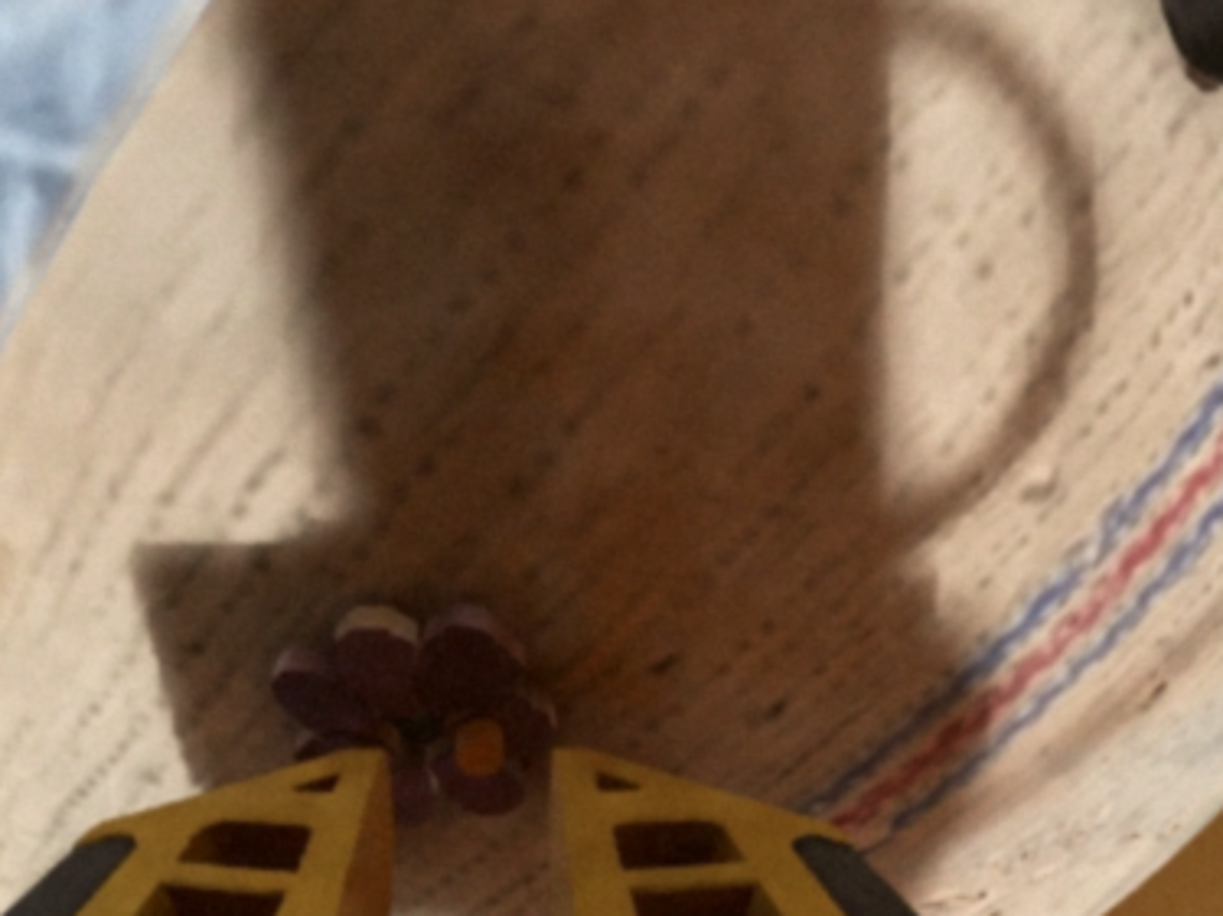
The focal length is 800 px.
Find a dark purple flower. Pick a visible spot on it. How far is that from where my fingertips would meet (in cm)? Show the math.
Where the fingertips would meet: at (470, 774), depth ≈ 9.2 cm
Dark purple flower: at (484, 647), depth ≈ 9.3 cm
Forward = object depth - fingertip depth = 9.3 - 9.2 = 0.1 cm
Right of the fingertips ≈ 0.2 cm
Down from the fingertips ≈ -1.6 cm
Total distance = √(forward² + right² + down²) = √(0.1² + 0.2² + (-1.6)²) = 1.6 cm
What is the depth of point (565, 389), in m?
0.08
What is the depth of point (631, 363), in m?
0.08
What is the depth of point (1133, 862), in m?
0.14
